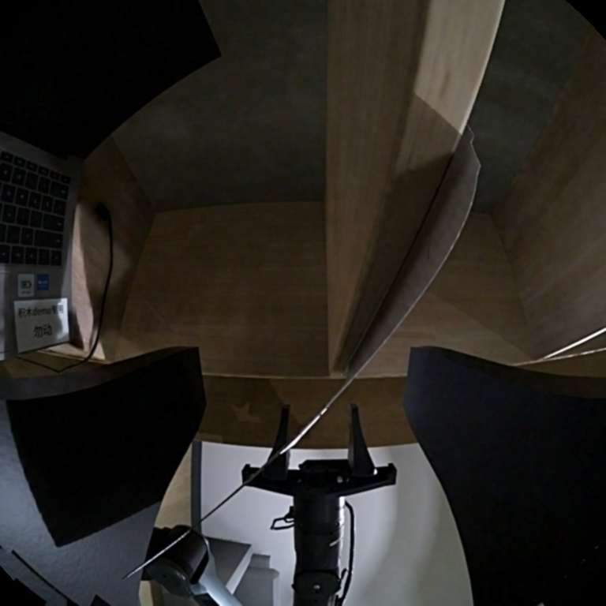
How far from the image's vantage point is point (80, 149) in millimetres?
225

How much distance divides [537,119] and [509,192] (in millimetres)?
217

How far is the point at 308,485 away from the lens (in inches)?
9.56

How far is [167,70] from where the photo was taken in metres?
0.21

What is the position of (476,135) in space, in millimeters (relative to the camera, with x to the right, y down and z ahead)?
(331, -319, 384)

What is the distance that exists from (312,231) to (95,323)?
1.188 feet

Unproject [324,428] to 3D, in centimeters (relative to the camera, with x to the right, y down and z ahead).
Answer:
(3.2, 18.3, 37.5)

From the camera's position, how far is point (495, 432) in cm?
3.7

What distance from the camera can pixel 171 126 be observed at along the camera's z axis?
40.4cm

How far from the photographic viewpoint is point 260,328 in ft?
1.22

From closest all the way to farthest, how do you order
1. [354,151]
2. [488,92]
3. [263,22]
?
[354,151] < [263,22] < [488,92]

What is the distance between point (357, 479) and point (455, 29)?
0.33m

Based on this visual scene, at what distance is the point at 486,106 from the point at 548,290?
36.5 cm

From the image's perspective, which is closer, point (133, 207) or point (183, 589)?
point (183, 589)

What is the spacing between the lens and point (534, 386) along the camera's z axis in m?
0.03

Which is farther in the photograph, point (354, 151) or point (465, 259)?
point (465, 259)

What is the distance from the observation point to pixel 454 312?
0.37 m
